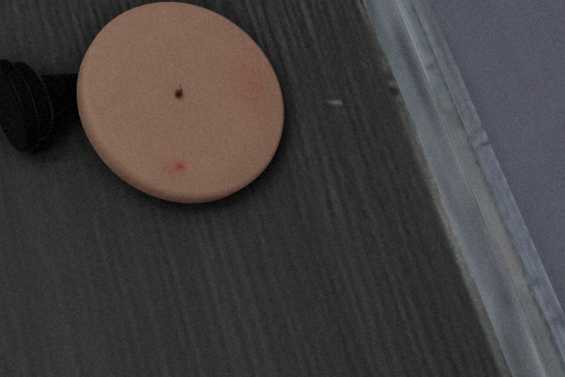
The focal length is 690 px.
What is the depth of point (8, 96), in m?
0.165
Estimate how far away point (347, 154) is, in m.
0.203
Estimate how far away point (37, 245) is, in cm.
17.0
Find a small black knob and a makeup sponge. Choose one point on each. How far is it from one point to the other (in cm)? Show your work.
Small black knob: pixel (16, 109), depth ≈ 16.3 cm
Makeup sponge: pixel (180, 101), depth ≈ 17.8 cm
Offset across the image ≈ 3.7 cm
Depth offset = 17.8 - 16.3 = 1.5 cm
Total distance = √(offset across the image² + depth offset²) = √(3.7² + 1.5²) = 4.0 cm
